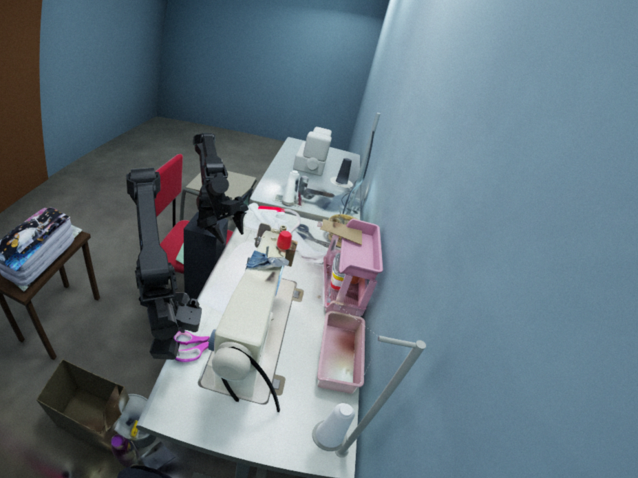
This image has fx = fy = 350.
By how much does the camera's distance to the surface at x=115, y=227 exceed its distance to the wooden stool at x=80, y=241? Measure in millimetres.
Answer:
Approximately 851 mm
How far into the scene is the white cone at x=328, y=428, counting from the camera? Measure in millimetres.
Answer:
Approximately 610 mm
Tell me whether the pink tray at x=337, y=371 is closer to the camera than the carton at x=71, y=408. Return a boolean.
Answer:
True
please estimate depth for the pink plastic rack at x=360, y=295
Measure in millimetres.
Answer:
Approximately 1157 mm
Can you tell if the beige sewing machine at x=244, y=325 is closer to the camera than the surface at x=121, y=292? Return a boolean.
Answer:
True
Which one's further back, the surface at x=11, y=410 or the surface at x=318, y=432?
Answer:
The surface at x=11, y=410
Give the depth of the surface at x=32, y=401 relative to the camera. Measure in millimetres.
Answer:
Approximately 1109 mm
What's the depth of the surface at x=47, y=346 in this frame? Measure in millimetres.
Answer:
Approximately 1269 mm
